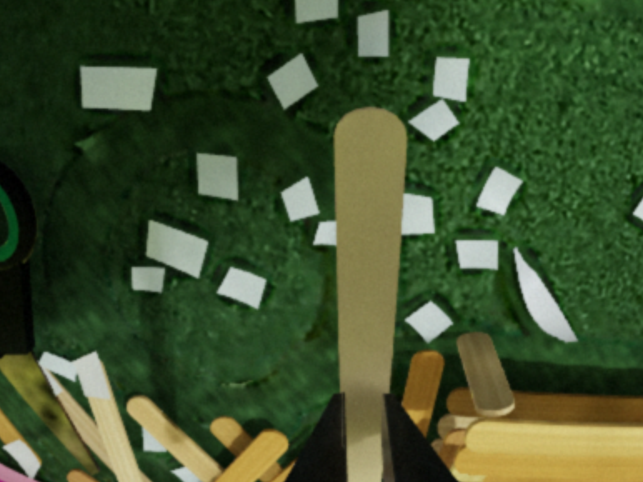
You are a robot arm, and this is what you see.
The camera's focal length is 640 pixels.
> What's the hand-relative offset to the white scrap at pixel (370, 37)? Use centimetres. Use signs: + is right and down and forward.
0.4, -5.3, 7.6
